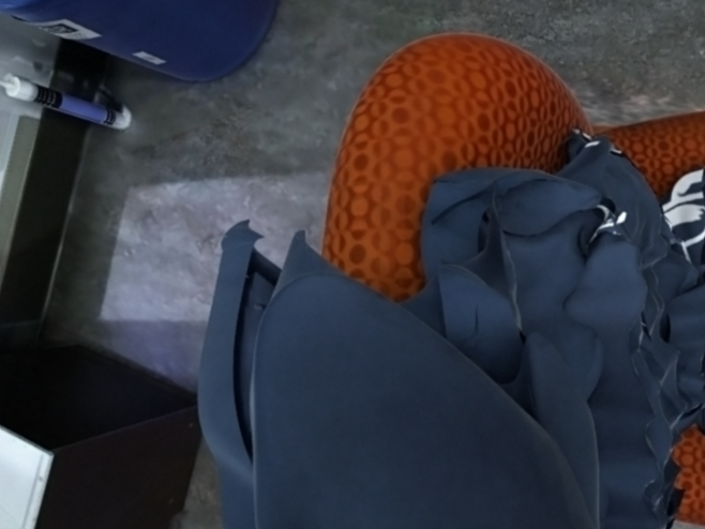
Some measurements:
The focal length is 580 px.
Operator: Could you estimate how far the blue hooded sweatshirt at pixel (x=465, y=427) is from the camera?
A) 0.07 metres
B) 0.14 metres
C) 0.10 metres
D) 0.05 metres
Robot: B
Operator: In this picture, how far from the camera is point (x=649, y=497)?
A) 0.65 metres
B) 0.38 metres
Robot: B
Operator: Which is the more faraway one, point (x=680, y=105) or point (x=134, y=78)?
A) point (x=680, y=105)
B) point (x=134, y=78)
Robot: B
